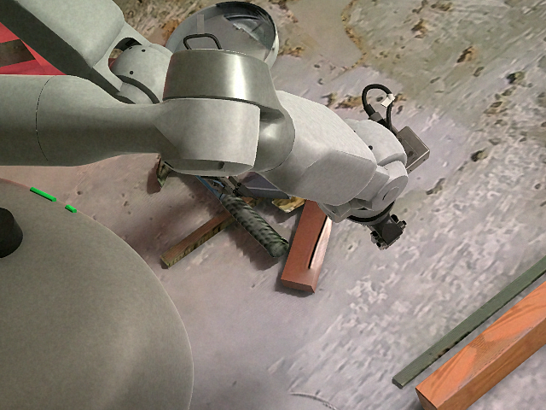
Where along the depth axis is the long brown wooden block at (449, 378), counting from the camera in m?
about 2.47 m

How far is the green thin strip at (443, 348) from the long brown wooden block at (449, 378) in m?
about 0.09 m

From this vantage point, how far off is the reddish-brown batten at (300, 272) in m?
about 2.68 m

Where along the depth axis is the brown thin wood strip at (221, 217), counting from the camera in m?
about 2.79 m

Tell me the distance from the viewpoint to the green thin strip at (443, 348). (in m)
about 2.56 m

How far is pixel (270, 95) from me, looking through this camera in m?
about 1.88 m

I want the one farther from the camera, pixel (241, 164) or pixel (12, 307).
pixel (12, 307)

what depth is pixel (53, 210) at
(in m)
about 2.55 m

